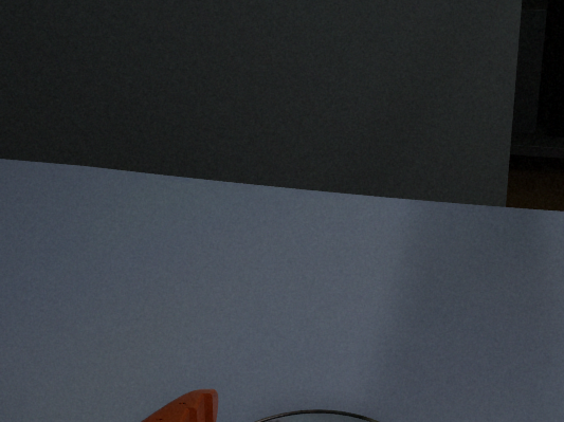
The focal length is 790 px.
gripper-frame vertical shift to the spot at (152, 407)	24mm down
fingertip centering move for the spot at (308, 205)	4mm to the right, then 17mm up
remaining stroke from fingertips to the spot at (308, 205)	154mm
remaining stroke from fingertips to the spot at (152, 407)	43mm
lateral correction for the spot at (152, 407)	left
